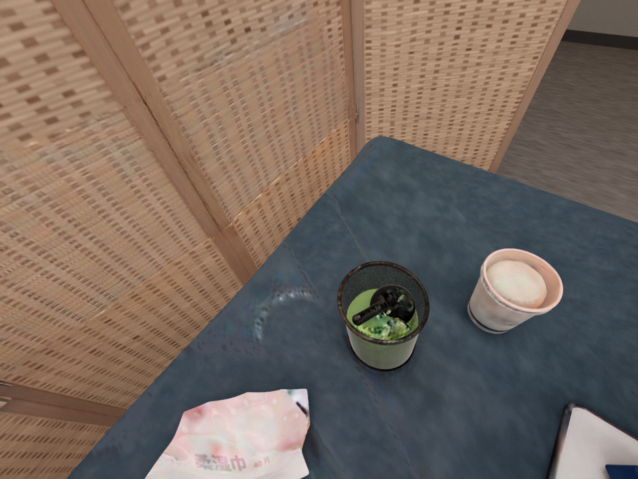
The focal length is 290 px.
How far is point <22, 45> located from point <33, 396>? I need it in centimeters. Return JSON.
Answer:
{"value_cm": 66.2}
Estimate depth: the green pen holder at <372, 352>. I need it in centimeters. Return JSON.
Answer:
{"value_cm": 30.2}
Which object lies further away from the lens, point <153, 150> or point <173, 471>? Return JSON.
Answer:
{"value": "point <153, 150>"}
Compare the depth of point <529, 5> and point <22, 45>. Which is farther? Return JSON.
Answer:
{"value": "point <529, 5>"}
